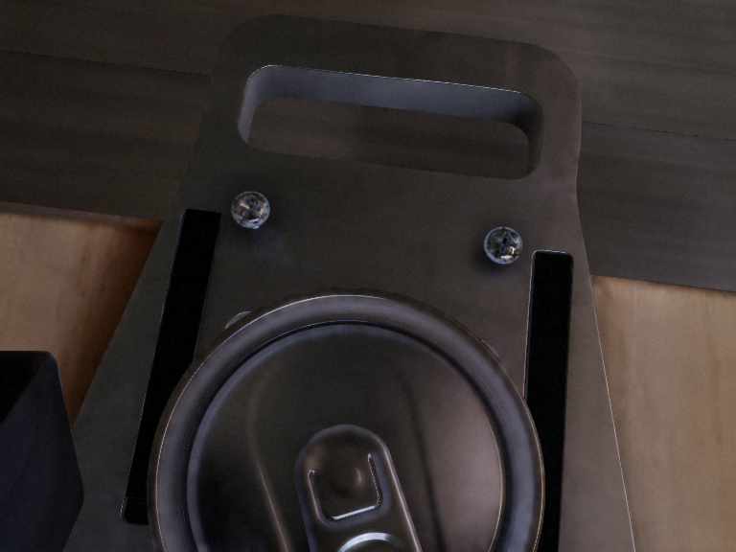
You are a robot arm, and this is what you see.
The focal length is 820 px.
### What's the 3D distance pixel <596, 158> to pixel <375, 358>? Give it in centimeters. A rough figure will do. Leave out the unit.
105

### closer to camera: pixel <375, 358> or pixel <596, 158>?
pixel <375, 358>

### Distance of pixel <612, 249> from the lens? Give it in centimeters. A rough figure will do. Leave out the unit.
107

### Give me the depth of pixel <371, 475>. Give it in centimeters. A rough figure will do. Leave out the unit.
11

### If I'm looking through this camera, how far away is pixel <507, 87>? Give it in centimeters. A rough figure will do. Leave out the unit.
28

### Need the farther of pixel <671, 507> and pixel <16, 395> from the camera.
pixel <671, 507>

